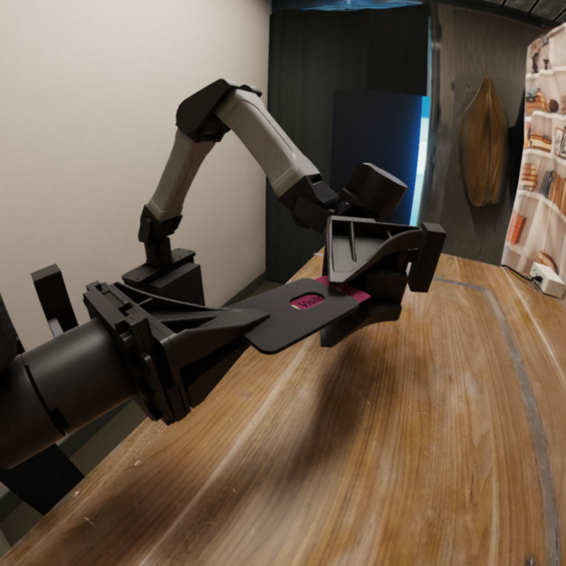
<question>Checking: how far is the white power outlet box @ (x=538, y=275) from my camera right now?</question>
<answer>612 millimetres.</answer>
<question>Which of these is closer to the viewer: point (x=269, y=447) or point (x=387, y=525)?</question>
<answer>The nearer one is point (x=387, y=525).</answer>
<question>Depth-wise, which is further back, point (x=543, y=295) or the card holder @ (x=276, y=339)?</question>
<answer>Point (x=543, y=295) is further.</answer>
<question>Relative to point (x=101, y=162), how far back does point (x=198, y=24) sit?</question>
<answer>Point (x=198, y=24) is 150 millimetres farther back.</answer>
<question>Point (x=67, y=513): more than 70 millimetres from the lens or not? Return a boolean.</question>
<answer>true</answer>
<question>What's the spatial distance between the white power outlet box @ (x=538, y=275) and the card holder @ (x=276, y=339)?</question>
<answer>Just about 863 millimetres.</answer>
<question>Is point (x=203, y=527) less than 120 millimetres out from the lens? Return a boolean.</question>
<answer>false</answer>
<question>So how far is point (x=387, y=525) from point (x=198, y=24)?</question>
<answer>Best guess: 1900 millimetres.</answer>
